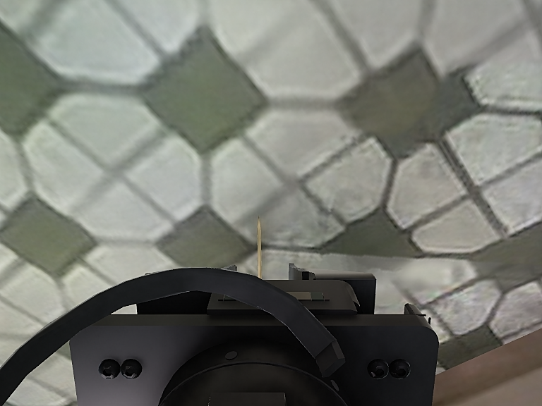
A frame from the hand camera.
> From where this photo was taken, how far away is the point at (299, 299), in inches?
approx. 4.8 inches
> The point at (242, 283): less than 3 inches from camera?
no
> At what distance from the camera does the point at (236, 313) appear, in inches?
approx. 4.6 inches
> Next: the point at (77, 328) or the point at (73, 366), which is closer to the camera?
the point at (77, 328)
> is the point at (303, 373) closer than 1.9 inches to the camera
no
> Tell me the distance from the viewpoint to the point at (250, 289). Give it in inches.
approx. 3.9 inches
